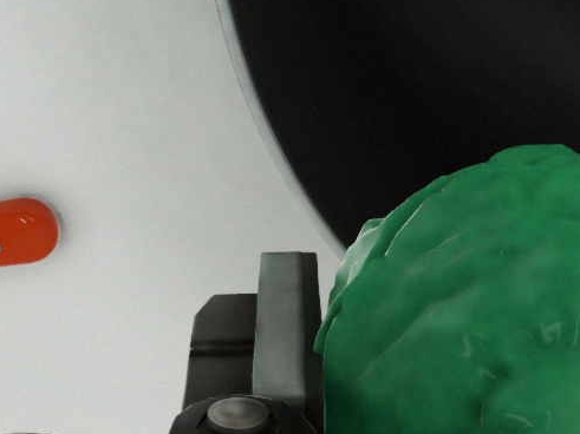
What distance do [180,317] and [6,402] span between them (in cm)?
6.1

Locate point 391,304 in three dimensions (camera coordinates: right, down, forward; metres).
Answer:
(0.009, 0.008, 0.132)

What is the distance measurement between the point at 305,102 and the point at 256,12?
0.073 ft

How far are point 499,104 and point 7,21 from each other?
0.377ft

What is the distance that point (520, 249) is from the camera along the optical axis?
0.424 feet

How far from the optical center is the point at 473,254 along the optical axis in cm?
13.0

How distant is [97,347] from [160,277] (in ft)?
0.102

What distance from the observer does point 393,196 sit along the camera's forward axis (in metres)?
0.269

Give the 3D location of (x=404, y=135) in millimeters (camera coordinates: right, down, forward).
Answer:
(23, -17, 292)

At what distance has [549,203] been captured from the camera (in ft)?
0.438

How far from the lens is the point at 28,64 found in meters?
0.339

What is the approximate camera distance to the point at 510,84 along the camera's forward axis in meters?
0.322

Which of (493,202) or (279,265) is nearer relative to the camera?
(493,202)

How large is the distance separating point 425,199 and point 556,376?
0.025 meters

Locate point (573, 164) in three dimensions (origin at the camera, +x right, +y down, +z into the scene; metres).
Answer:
(0.027, -0.005, 0.138)

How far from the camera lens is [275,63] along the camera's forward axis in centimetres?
23.7

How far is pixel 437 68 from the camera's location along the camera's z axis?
1.026ft

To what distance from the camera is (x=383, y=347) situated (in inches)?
5.18
